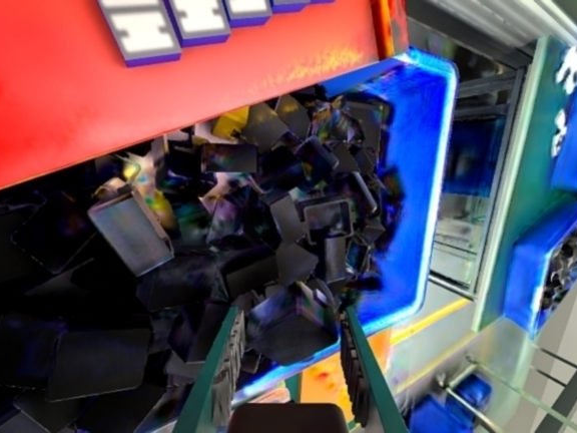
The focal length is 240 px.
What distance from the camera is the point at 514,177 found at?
672 mm

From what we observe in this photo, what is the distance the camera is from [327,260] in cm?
19.3

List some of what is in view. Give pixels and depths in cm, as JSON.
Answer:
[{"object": "black box", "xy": [306, 319], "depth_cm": 11.6}, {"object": "white work glove", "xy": [575, 61], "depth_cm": 64.3}]

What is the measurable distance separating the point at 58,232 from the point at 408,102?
394 mm

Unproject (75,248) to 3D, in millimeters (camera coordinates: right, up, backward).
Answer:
(-126, -19, -145)

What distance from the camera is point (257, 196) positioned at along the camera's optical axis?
0.575ft

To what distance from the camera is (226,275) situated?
153 mm

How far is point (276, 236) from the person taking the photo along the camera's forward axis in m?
0.19

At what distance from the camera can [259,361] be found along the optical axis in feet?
0.78

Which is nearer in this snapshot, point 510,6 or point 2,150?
point 2,150

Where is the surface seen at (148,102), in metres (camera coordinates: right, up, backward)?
(-0.058, 0.047, -0.100)

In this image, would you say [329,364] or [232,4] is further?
[329,364]

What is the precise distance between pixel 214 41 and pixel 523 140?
2.915 feet

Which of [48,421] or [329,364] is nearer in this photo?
[48,421]

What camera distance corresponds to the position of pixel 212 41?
0.10m

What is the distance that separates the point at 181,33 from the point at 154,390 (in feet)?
0.66

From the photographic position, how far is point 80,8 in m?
0.09

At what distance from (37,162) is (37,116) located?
16 mm
